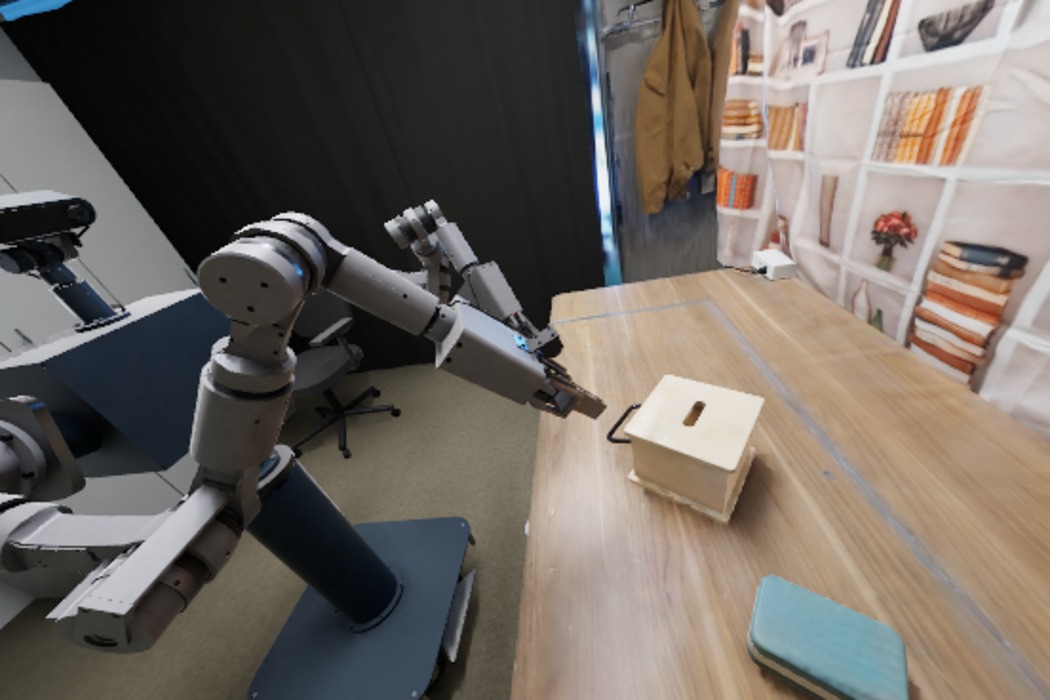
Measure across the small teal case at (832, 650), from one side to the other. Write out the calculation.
Real span ≈ 8.7 cm
Edge pixels: (808, 694), (855, 611)
Span in the image = sqrt((855 - 808)^2 + (694 - 611)^2) = 95 px
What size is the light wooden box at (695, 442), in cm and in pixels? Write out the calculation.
Real span ≈ 20.0 cm
Edge pixels: (633, 417), (751, 464)
Span in the image = sqrt((751 - 633)^2 + (464 - 417)^2) = 127 px
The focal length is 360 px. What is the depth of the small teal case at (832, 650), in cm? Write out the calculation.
Depth = focal length * real span / span in the image = 360 * 8.7 / 95 = 33.0 cm
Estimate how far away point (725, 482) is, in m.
0.45
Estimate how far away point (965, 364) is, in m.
0.60
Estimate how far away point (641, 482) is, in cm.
55.0
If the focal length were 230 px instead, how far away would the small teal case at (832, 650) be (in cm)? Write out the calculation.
Depth = focal length * real span / span in the image = 230 * 8.7 / 95 = 21.1 cm
